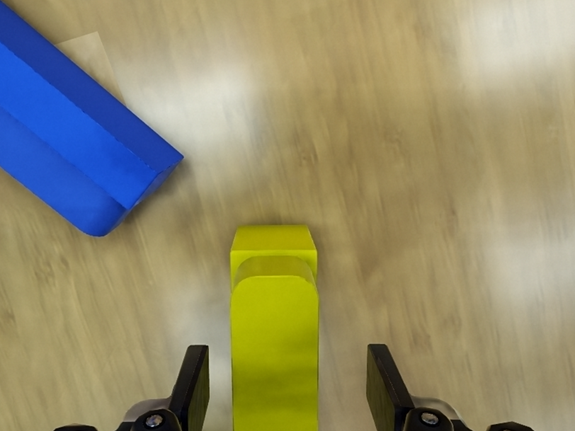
### Are my finger tips less than 0.047 m off from the spot at <317, 80>?
no

### Is the spot at <571, 123> leftwards compared to the claw?
no

### Project the fingertip-to-spot at <571, 123> vector onto the approach axis: how long is it?
about 0.037 m

